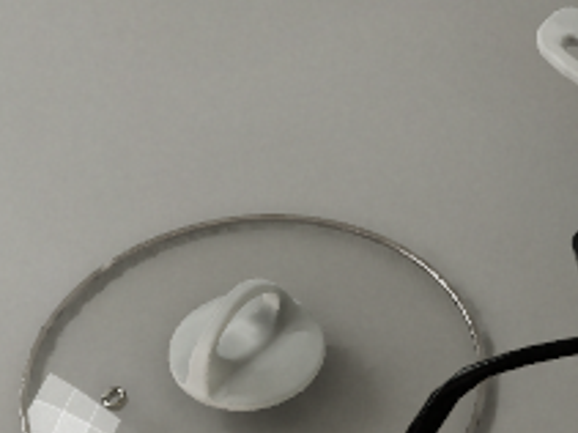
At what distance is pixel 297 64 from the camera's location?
1.12 m

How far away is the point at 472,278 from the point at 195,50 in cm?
20.8

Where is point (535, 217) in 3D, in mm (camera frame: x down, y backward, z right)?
(0, -1031, 108)

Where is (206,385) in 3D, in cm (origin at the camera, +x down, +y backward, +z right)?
(6.8, -93.9, -3.3)

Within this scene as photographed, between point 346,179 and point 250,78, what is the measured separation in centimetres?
8.8

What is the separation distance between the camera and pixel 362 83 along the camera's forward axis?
1.11 meters

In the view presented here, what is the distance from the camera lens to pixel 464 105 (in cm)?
108.9

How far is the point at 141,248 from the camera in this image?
3.390 ft

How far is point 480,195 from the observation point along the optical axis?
1.04m

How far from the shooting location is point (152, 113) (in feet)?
3.62

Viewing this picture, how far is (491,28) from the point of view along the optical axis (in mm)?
1128

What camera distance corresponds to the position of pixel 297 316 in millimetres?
968

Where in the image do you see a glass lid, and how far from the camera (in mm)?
(195, 393), 943 mm
